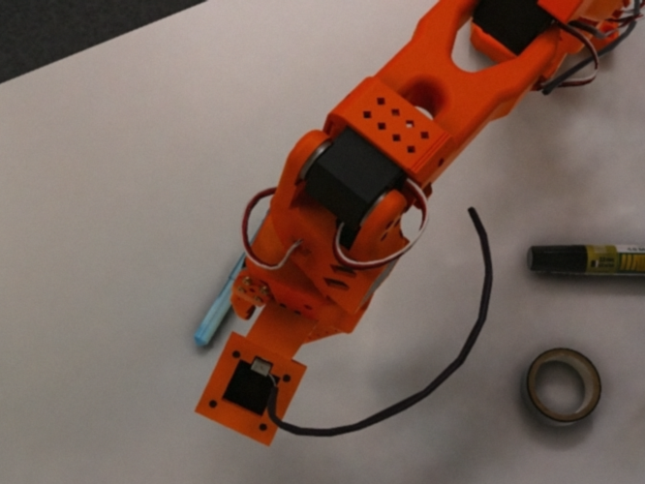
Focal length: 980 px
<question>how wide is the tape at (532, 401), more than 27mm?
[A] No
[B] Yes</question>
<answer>[B] Yes</answer>
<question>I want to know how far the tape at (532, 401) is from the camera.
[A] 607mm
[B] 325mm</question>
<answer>[A] 607mm</answer>
